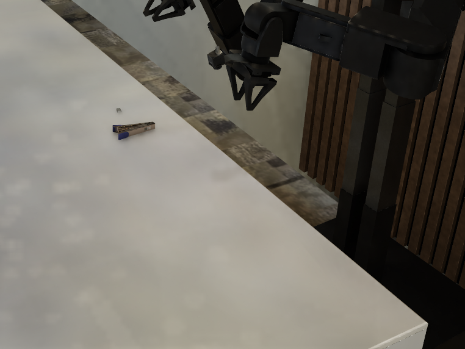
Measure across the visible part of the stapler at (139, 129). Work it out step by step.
True span ~ 8.3 cm
Edges: (115, 132), (154, 128)
Span in pixels = sqrt((154 - 115)**2 + (132 - 128)**2) = 39 px
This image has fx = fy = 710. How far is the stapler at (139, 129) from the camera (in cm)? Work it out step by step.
Distance from the camera = focal length * true span / span in pixels = 710 * 8.3 / 39 = 151.1 cm
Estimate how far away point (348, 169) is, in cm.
208.1
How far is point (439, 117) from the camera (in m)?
2.45
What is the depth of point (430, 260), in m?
2.66
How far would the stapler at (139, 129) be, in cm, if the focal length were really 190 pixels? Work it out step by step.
Distance from the camera = focal length * true span / span in pixels = 190 * 8.3 / 39 = 40.4 cm
